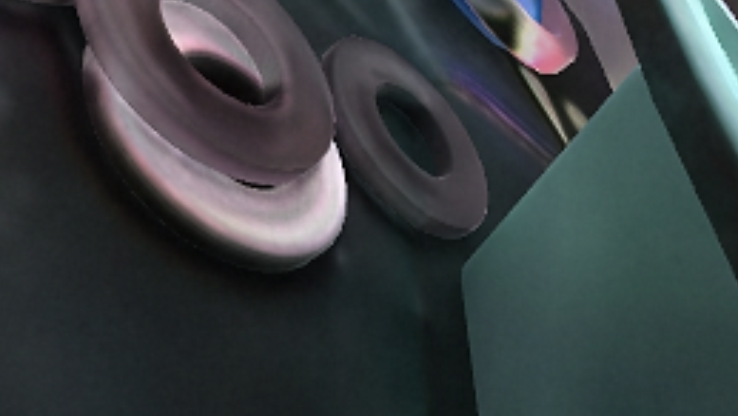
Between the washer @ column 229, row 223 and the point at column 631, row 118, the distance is 3 inches.
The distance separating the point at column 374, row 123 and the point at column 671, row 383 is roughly 4 inches.
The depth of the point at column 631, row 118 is 7 inches.
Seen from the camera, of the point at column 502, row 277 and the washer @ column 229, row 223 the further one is the point at column 502, row 277.
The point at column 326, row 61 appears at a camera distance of 8 inches.
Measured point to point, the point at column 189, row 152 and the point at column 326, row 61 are 3 inches apart.
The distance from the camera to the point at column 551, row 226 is 7 inches.
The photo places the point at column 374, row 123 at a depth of 8 inches.
